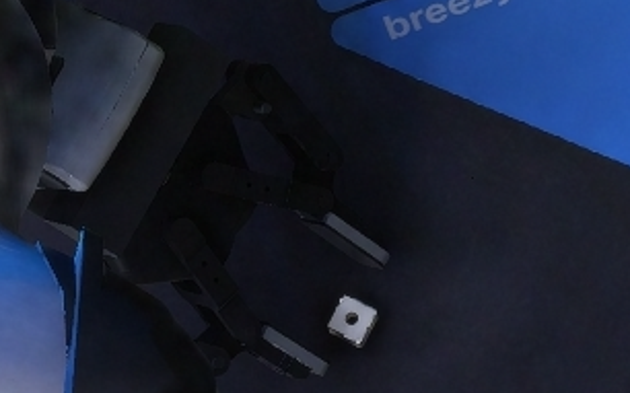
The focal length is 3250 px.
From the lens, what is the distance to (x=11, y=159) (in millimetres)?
858

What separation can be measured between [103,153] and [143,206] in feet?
0.106

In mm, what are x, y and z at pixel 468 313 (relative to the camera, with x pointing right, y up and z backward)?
(67, -51, -1417)

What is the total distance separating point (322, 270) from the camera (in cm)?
142.7

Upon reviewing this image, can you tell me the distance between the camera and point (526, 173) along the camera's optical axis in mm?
1430

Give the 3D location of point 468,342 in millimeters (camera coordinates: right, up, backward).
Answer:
(67, -64, -1414)

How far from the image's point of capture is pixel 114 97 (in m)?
1.237

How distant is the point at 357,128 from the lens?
144.1cm

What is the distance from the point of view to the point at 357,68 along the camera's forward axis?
4.750ft

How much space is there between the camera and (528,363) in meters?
1.410

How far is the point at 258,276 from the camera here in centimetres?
142.9
